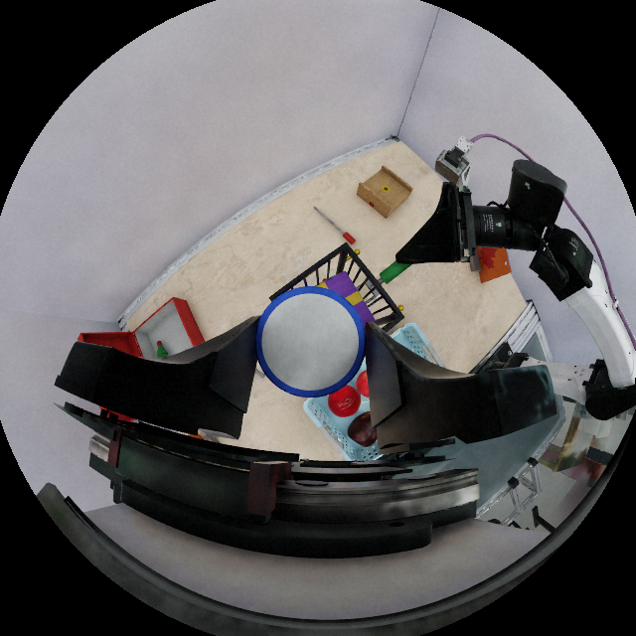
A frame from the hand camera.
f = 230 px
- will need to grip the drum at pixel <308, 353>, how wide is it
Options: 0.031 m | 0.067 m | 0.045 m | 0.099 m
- 0.067 m
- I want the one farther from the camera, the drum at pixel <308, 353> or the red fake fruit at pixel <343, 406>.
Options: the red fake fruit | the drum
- the red fake fruit
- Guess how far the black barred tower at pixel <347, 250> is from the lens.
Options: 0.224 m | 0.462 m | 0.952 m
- 0.224 m
